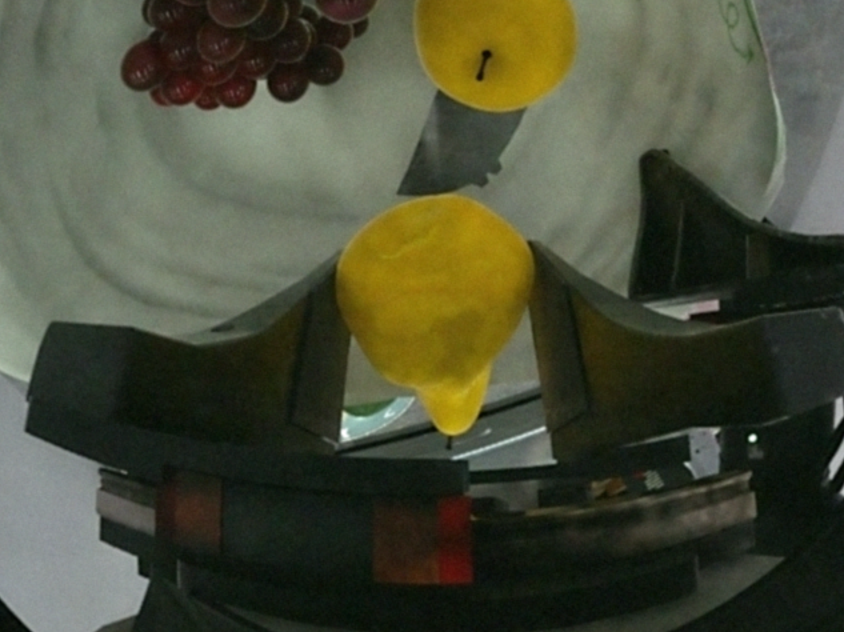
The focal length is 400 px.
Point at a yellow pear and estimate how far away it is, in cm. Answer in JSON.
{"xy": [424, 279], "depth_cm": 10.6}
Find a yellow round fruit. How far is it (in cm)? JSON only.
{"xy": [530, 43], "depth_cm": 13.9}
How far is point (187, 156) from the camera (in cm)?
19.1
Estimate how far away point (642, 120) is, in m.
0.19
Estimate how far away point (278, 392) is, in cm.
7.9
